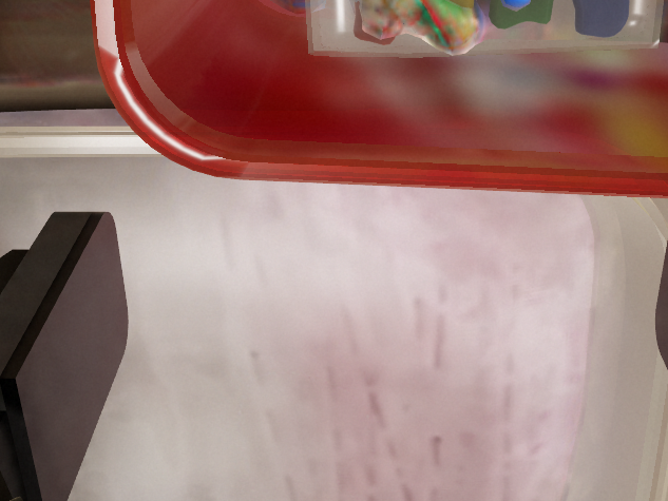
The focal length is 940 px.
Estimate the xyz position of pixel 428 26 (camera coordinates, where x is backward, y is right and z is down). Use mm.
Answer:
(-190, 19, -46)

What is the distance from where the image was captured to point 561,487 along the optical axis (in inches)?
10.72

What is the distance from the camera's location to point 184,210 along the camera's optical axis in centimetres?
22.7

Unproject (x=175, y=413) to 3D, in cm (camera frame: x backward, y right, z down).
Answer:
(-25.6, -4.2, 4.4)

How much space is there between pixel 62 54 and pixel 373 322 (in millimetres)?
99

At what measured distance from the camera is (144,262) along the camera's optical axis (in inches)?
9.13

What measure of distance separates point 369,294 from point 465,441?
0.054 m

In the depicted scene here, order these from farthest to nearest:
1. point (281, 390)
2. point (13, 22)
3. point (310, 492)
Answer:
1. point (310, 492)
2. point (281, 390)
3. point (13, 22)

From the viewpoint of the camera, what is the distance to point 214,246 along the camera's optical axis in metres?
0.229

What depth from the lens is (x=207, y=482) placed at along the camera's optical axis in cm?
27.1

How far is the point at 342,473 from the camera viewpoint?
266mm

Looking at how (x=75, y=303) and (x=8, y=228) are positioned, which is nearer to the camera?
(x=75, y=303)

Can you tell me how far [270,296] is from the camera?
0.767 feet

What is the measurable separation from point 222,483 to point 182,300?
0.065 meters

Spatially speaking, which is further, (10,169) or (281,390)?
(281,390)

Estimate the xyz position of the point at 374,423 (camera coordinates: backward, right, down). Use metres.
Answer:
(-0.254, 0.011, 0.046)

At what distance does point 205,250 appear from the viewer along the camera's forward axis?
0.229 m

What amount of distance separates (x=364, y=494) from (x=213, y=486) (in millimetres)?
43

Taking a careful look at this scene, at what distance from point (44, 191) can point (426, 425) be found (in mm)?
115

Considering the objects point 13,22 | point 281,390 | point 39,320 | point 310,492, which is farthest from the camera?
point 310,492

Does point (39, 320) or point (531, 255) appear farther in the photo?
point (531, 255)

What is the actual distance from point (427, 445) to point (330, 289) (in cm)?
5.7

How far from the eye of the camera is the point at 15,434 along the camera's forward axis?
0.096 m
